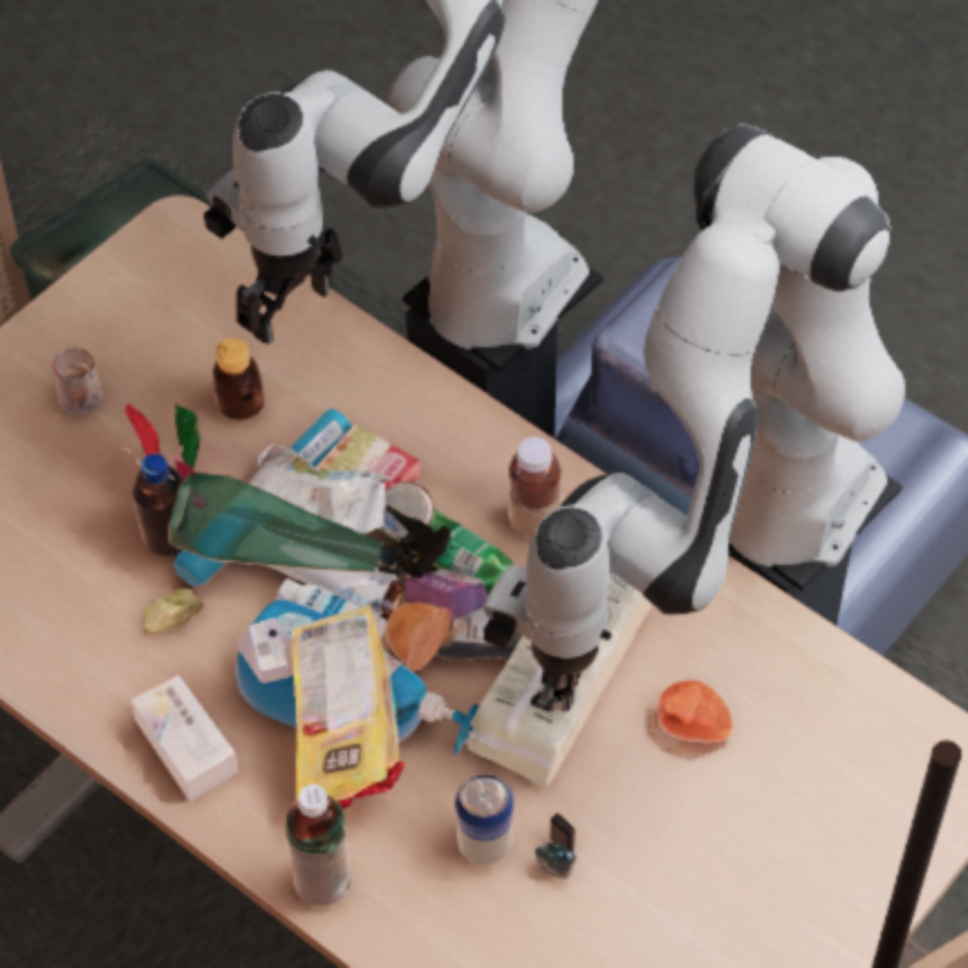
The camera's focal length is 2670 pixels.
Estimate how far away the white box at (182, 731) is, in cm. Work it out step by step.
Real size ≈ 13.6 cm
Opposite edges: (153, 688), (217, 784)
Apparent size = sqrt((217 - 153)^2 + (784 - 688)^2) = 115 px
Distance from the camera = focal length * real size / apparent size = 2670 * 13.6 / 115 = 315.8 cm
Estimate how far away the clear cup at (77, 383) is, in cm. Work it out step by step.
Real size ≈ 8.5 cm
Opposite edges: (71, 347), (83, 414)
Apparent size = sqrt((83 - 71)^2 + (414 - 347)^2) = 68 px
Distance from the camera = focal length * real size / apparent size = 2670 * 8.5 / 68 = 333.8 cm
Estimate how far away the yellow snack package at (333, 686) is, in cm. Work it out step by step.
Real size ≈ 20.7 cm
Opposite edges: (322, 618), (353, 797)
Apparent size = sqrt((353 - 322)^2 + (797 - 618)^2) = 182 px
Distance from the camera = focal length * real size / apparent size = 2670 * 20.7 / 182 = 303.7 cm
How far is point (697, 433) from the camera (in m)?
2.747
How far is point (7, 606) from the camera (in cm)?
318.7
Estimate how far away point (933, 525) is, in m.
3.787
